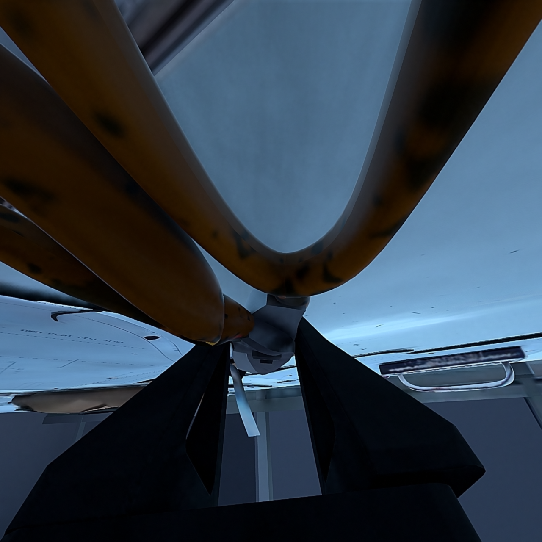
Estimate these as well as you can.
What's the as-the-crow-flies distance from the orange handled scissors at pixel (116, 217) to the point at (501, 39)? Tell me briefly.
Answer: Around 40 mm.
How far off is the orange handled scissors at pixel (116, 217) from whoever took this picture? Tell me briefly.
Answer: 30 mm, roughly.
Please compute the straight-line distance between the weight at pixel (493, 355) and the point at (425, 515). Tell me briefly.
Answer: I'd say 583 mm.
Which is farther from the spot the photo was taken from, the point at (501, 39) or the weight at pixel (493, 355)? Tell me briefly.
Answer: That would be the weight at pixel (493, 355).
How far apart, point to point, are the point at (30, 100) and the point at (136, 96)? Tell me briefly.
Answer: Estimated: 13 mm.
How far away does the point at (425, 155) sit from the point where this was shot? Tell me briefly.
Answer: Its depth is about 20 mm.
